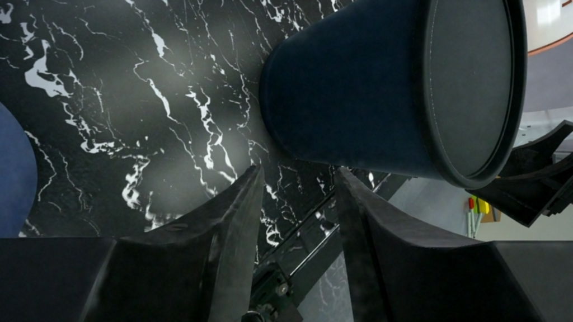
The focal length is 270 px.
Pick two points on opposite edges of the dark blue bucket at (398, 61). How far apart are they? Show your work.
Actual size ~ 34.0 cm
Opposite edges: (258, 94), (525, 94)
Size in the image = 525 - 258 = 267 px
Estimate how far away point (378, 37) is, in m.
0.23
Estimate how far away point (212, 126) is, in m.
0.38
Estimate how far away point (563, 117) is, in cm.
47.6
